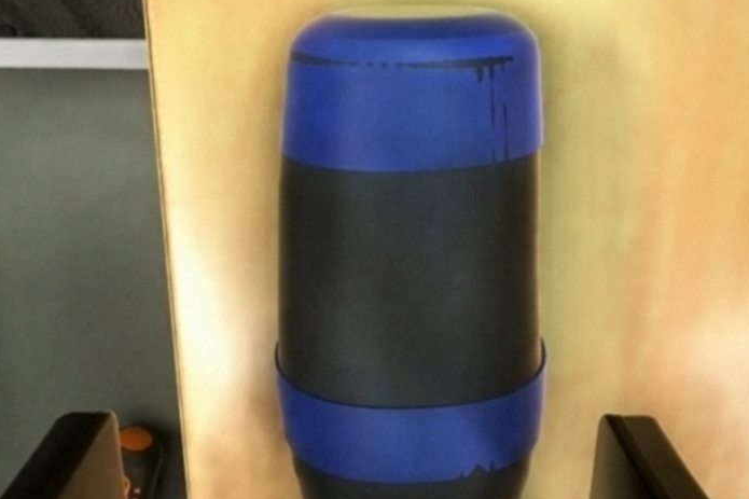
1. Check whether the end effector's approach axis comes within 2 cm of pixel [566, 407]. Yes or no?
No.
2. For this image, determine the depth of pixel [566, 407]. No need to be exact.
13 cm.
